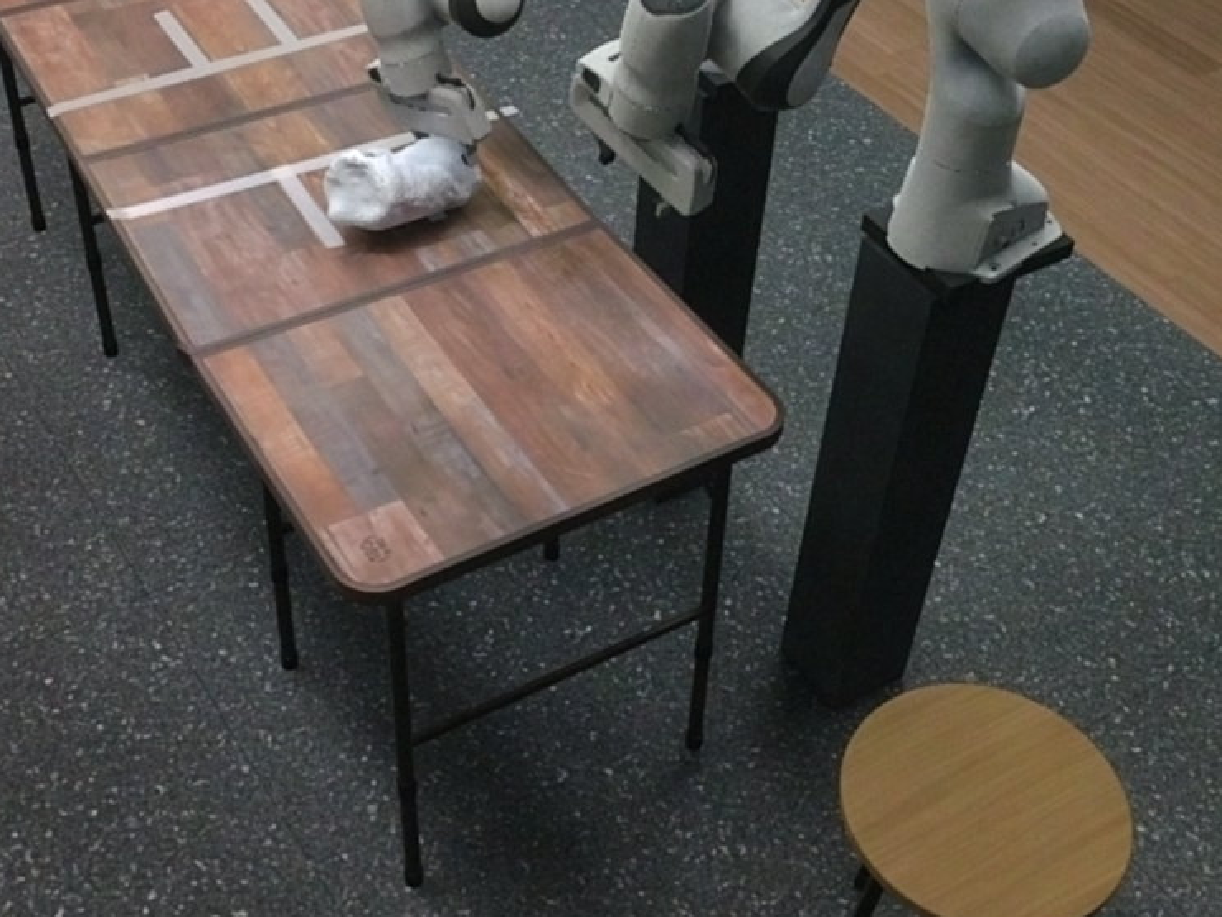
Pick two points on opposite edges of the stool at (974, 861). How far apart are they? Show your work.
True span ~ 30.3 cm
Edges: (852, 844), (1121, 883)
Span in pixels = sqrt((1121 - 852)**2 + (883 - 844)**2) = 272 px
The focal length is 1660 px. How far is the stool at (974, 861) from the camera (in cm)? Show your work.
Distance = focal length * true span / span in pixels = 1660 * 30.3 / 272 = 184.9 cm
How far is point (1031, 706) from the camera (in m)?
2.050
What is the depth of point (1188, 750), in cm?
255.5
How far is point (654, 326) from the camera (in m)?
2.146
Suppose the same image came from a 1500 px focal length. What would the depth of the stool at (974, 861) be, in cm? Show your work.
Distance = focal length * true span / span in pixels = 1500 * 30.3 / 272 = 167.1 cm
